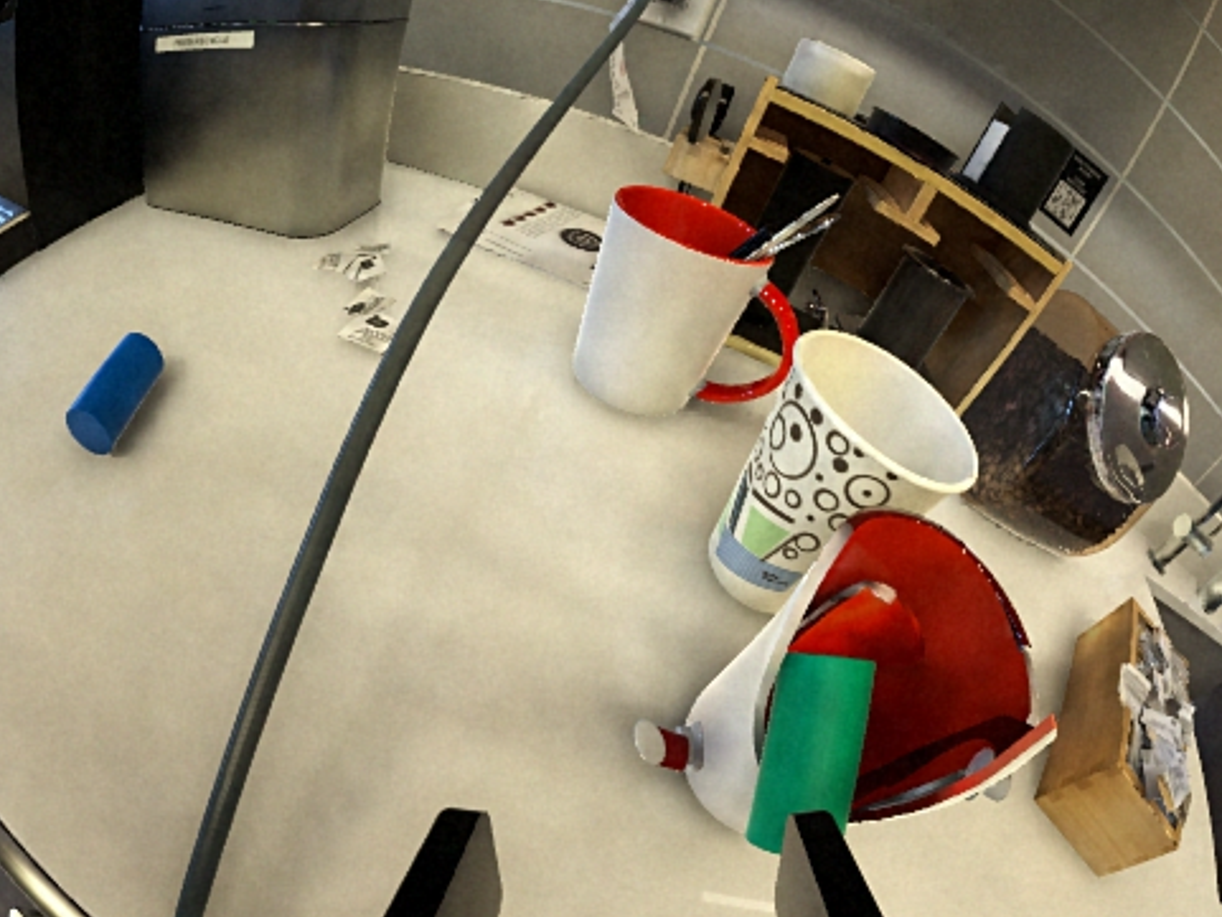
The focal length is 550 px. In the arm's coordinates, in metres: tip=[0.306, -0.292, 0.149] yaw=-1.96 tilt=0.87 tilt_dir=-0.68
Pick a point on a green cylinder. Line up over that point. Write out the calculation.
Green cylinder: pixel (806, 745)
Going straight down, the gripper lands at: (529, 869)
Offset right in the image ≈ 0.062 m
Offset up in the image ≈ 0.032 m
Image right, in the arm's axes = (cos(yaw), sin(yaw)) = (cos(-1.96), sin(-1.96)) = (-0.379, -0.925)
Image up, in the arm's axes = (-sin(yaw), cos(yaw)) = (0.925, -0.379)
Move = offset right × image right + offset up × image up = 0.062 × (-0.379, -0.925) + 0.032 × (0.925, -0.379) = (0.006, -0.069) m
Goal = tip + move = (0.306, -0.292) + (0.006, -0.069) = (0.312, -0.361) m
Length of the move = √(0.006² + (-0.069)²) = 0.069 m
Lined up before moving (within 0.02 m)? 0.069 ≥ 0.02, so no
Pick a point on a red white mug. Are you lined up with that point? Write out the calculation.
Red white mug: pixel (715, 748)
Going straight down, the gripper lands at: (529, 869)
Offset right in the image ≈ 0.056 m
Offset up in the image ≈ 0.043 m
Image right, in the arm's axes = (cos(yaw), sin(yaw)) = (cos(-1.96), sin(-1.96)) = (-0.379, -0.925)
Image up, in the arm's axes = (-sin(yaw), cos(yaw)) = (0.925, -0.379)
Move = offset right × image right + offset up × image up = 0.056 × (-0.379, -0.925) + 0.043 × (0.925, -0.379) = (0.019, -0.068) m
Goal = tip + move = (0.306, -0.292) + (0.019, -0.068) = (0.325, -0.360) m
Length of the move = √(0.019² + (-0.068)²) = 0.071 m
Lined up (within 0.02 m)? 0.071 ≥ 0.02, so no
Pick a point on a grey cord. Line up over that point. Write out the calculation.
Grey cord: pixel (207, 836)
Going straight down, the gripper lands at: (529, 869)
Offset right in the image ≈ -0.094 m
Offset up in the image ≈ -0.015 m (measured parallel to the ground, though from here the point appears above the landing spot)
Image right, in the arm's axes = (cos(yaw), sin(yaw)) = (cos(-1.96), sin(-1.96)) = (-0.379, -0.925)
Image up, in the arm's axes = (-sin(yaw), cos(yaw)) = (0.925, -0.379)
Move = offset right × image right + offset up × image up = -0.094 × (-0.379, -0.925) + (-0.015) × (0.925, -0.379) = (0.022, 0.093) m
Goal = tip + move = (0.306, -0.292) + (0.022, 0.093) = (0.328, -0.199) m
Length of the move = √(0.022² + 0.093²) = 0.096 m
Lined up before moving (within 0.02 m)? 0.096 ≥ 0.02, so no
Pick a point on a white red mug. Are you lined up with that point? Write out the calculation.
White red mug: pixel (666, 275)
Going straight down, the gripper lands at: (529, 869)
Offset right in the image ≈ 0.019 m
Offset up in the image ≈ 0.233 m
Image right, in the arm's axes = (cos(yaw), sin(yaw)) = (cos(-1.96), sin(-1.96)) = (-0.379, -0.925)
Image up, in the arm's axes = (-sin(yaw), cos(yaw)) = (0.925, -0.379)
Move = offset right × image right + offset up × image up = 0.019 × (-0.379, -0.925) + 0.233 × (0.925, -0.379) = (0.208, -0.106) m
Goal = tip + move = (0.306, -0.292) + (0.208, -0.106) = (0.514, -0.398) m
Length of the move = √(0.208² + (-0.106)²) = 0.233 m
Lined up (within 0.02 m)? 0.233 ≥ 0.02, so no
